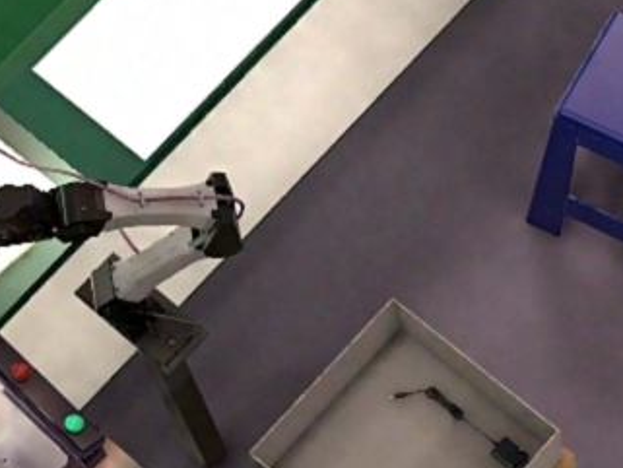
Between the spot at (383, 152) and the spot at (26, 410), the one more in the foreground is the spot at (26, 410).
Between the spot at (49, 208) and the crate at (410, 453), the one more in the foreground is the spot at (49, 208).
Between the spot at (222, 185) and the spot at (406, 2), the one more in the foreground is the spot at (222, 185).
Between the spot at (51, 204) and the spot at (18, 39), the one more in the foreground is the spot at (51, 204).
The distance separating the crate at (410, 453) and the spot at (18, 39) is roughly 3 ft.
